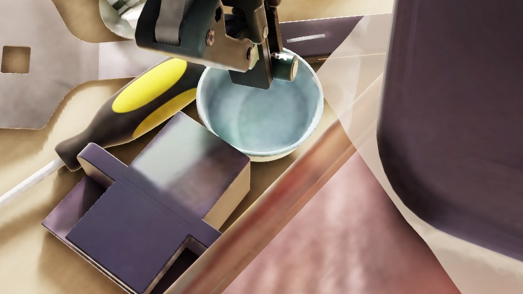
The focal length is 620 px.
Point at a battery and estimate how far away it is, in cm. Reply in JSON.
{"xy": [285, 64], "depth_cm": 31.3}
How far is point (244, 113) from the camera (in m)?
0.366
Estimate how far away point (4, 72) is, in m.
0.380
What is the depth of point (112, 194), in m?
0.307
